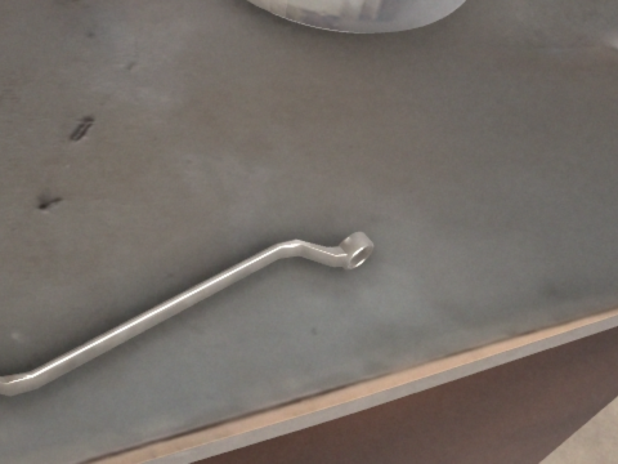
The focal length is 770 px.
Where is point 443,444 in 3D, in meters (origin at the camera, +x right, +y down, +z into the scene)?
(0.138, 0.218, 0.795)

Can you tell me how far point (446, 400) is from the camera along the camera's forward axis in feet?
2.187

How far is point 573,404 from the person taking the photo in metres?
0.880

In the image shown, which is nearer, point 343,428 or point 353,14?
point 353,14

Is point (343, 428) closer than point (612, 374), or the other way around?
point (343, 428)

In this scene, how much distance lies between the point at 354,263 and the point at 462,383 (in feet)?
0.731

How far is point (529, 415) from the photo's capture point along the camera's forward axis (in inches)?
33.14

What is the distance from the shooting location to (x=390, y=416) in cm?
64.4

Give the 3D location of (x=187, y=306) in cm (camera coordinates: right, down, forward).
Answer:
(-6.8, 4.1, 43.0)

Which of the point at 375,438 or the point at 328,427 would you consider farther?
the point at 375,438

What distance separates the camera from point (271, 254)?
45.3 centimetres

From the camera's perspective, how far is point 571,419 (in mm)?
947

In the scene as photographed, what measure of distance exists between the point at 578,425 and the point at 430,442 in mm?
329

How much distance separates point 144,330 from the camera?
1.373 ft

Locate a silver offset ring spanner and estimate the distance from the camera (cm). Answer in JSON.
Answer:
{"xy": [352, 253], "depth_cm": 46.0}

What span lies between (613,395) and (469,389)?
348 millimetres

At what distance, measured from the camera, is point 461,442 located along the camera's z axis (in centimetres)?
82.1

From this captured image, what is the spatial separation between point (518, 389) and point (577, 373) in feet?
0.256
